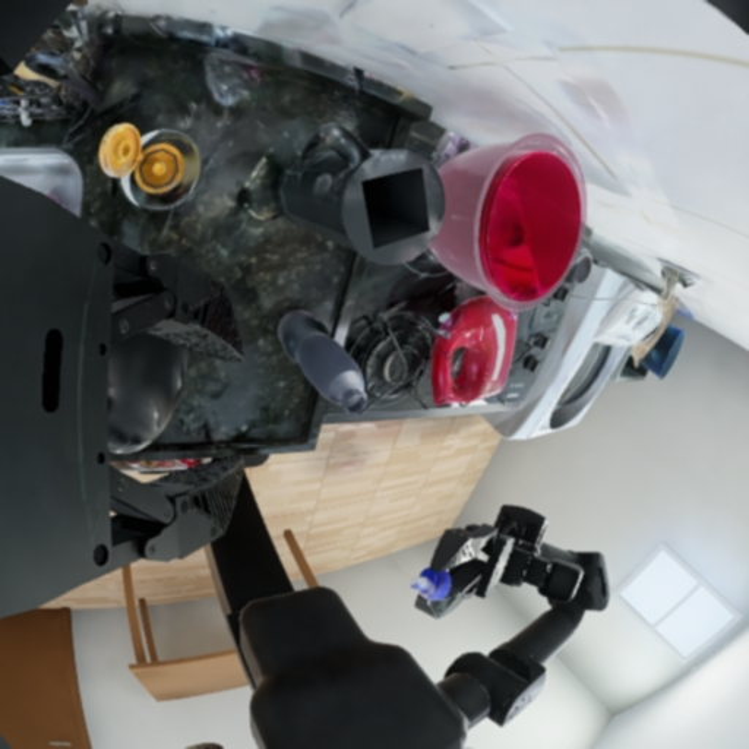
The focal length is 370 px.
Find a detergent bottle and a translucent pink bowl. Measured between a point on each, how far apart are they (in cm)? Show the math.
Detergent bottle: pixel (340, 369), depth ~ 39.2 cm
Translucent pink bowl: pixel (451, 237), depth ~ 38.0 cm
Offset in the image plane ~ 18.8 cm
Depth offset = 39.2 - 38.0 = 1.2 cm
Straight-line distance = sqrt(offset in the image plane**2 + depth offset**2) = sqrt(18.8**2 + 1.2**2) = 18.8 cm
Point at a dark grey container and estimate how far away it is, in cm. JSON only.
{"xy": [398, 201], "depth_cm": 34.0}
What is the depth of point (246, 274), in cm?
45.1
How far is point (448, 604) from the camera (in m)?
0.310
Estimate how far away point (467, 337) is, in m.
0.569
